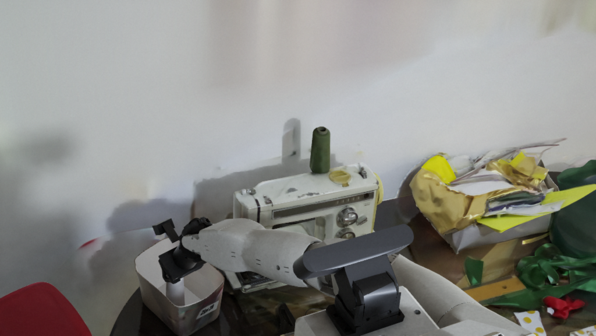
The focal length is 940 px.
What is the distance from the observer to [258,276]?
2.301 m

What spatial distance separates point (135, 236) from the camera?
7.856ft

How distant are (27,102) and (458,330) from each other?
1.216 metres

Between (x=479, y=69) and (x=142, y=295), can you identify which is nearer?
(x=142, y=295)

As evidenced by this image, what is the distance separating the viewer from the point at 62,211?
2.261m

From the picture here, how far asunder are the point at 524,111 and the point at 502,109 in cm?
7.9

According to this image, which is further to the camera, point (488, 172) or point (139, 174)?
point (488, 172)

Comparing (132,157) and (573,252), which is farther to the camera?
(573,252)

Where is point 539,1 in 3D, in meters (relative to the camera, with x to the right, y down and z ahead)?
(0.633, -0.436, 2.455)

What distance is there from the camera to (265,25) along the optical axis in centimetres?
217.5

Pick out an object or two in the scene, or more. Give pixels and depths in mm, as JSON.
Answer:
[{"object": "red fabric scrap", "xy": [562, 310], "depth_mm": 2314}, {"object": "green satin ribbon", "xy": [539, 263], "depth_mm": 2453}, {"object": "whitish-grey sheet", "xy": [529, 212], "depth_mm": 2414}, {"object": "yellow sheet", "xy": [496, 221], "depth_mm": 2380}, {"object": "shiny gold crumpled sheet", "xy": [515, 172], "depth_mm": 2622}]

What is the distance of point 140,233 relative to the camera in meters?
2.395

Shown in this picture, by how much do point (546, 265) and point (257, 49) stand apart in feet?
3.093

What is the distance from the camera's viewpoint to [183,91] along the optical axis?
219.5 centimetres

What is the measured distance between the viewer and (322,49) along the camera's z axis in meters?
2.277

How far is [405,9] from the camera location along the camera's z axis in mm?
2302

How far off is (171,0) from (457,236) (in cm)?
97.5

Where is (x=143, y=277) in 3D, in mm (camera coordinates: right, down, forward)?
(-355, 251, 2151)
